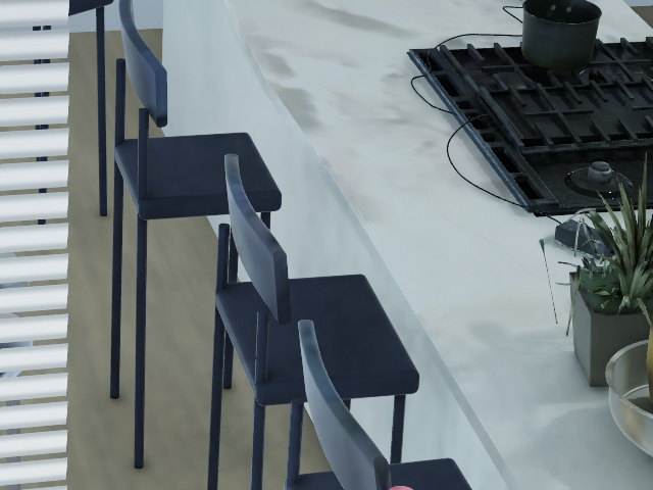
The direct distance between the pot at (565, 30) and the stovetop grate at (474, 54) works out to 0.22 meters.
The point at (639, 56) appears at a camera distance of 5.09 meters.
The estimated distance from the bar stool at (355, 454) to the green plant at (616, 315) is 0.45 meters.
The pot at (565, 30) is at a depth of 4.84 meters.
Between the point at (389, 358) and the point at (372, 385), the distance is 0.08 meters.
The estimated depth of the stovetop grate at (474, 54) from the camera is 4.95 meters.
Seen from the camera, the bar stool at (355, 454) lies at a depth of 3.53 meters.
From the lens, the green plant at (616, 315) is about 3.56 meters away.
